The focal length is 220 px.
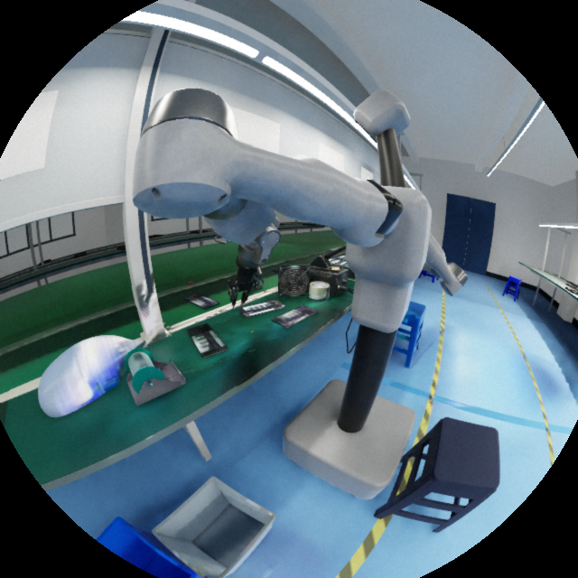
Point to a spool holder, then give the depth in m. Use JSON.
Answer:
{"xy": [149, 383], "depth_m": 0.337}

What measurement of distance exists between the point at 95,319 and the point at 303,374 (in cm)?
135.2

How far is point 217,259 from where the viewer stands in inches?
59.96

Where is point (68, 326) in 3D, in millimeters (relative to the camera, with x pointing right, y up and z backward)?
(-855, -145, -526)

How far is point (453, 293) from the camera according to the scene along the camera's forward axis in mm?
704

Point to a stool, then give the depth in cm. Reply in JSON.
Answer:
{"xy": [452, 452], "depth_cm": 43.6}

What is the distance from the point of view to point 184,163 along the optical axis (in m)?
0.121

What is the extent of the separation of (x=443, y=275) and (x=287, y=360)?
1.302 meters

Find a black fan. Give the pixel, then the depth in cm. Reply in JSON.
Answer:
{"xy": [298, 283], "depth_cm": 87.9}

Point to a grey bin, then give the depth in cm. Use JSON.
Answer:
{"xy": [234, 526], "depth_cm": 49.9}

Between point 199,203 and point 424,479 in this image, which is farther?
point 424,479

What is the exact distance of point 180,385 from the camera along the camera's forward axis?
15.68 inches

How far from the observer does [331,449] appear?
702mm

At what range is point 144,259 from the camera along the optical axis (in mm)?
474

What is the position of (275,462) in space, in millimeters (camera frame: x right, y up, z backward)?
(-65, -869, -849)

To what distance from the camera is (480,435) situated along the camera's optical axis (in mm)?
449

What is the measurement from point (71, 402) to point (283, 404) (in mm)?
1183

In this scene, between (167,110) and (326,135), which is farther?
(326,135)

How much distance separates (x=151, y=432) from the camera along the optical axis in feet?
0.906

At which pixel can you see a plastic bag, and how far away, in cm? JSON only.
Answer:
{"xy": [88, 382], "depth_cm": 30.1}

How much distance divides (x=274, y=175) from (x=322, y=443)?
36.70 inches

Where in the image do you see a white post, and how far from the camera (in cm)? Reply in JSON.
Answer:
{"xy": [144, 96], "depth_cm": 31.3}

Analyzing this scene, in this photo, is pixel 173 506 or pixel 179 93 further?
pixel 173 506
